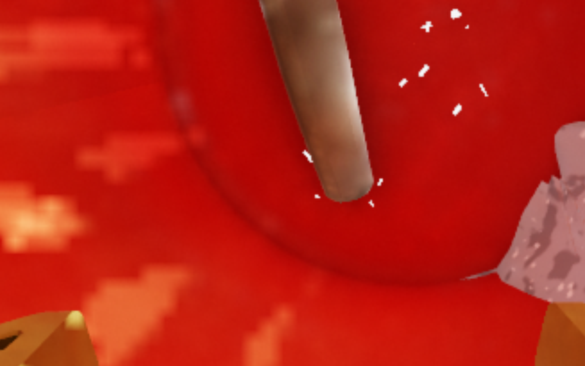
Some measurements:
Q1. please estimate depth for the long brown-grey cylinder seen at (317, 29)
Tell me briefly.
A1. The long brown-grey cylinder seen at (317, 29) sits about 10 in away.

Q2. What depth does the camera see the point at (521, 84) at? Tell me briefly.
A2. 11 in.

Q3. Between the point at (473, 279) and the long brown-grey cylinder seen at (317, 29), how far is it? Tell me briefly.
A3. Roughly 5 in in a straight line.

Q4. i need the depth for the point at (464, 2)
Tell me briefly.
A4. Its depth is about 11 in.

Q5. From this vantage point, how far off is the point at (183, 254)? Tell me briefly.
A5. Its depth is about 11 in.

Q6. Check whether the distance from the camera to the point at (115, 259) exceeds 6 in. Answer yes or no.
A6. Yes

